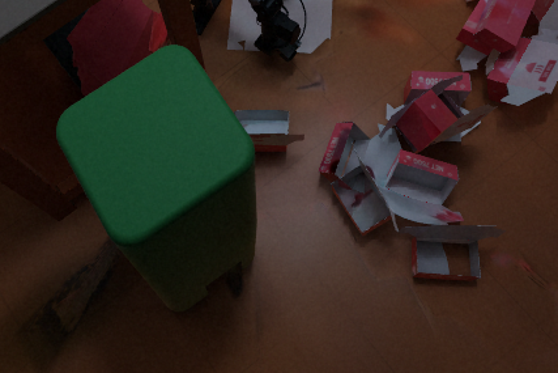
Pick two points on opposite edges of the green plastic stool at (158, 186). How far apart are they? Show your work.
Actual size: about 29.4 cm
Edges: (103, 224), (245, 129)
Apparent size = sqrt((245 - 103)^2 + (224 - 129)^2) = 171 px
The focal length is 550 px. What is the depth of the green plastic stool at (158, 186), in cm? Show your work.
Depth = focal length * actual size / apparent size = 550 * 29.4 / 171 = 94.6 cm
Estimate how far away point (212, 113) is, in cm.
98.5
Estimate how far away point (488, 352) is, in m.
1.544
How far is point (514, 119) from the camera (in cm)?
175.4
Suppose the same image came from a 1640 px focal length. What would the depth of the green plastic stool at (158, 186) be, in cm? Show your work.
Depth = focal length * actual size / apparent size = 1640 * 29.4 / 171 = 282.0 cm
